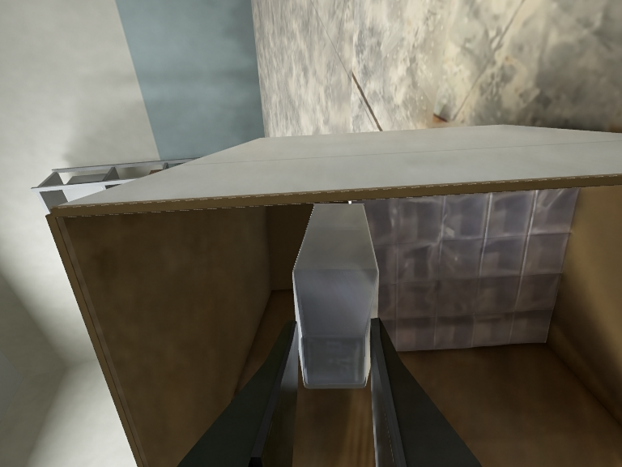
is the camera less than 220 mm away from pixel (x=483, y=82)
no
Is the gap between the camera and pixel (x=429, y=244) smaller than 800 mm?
yes
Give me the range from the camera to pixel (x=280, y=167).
200 mm
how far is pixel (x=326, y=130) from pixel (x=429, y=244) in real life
1073 mm
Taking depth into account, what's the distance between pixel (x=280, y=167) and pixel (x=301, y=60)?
1526 mm
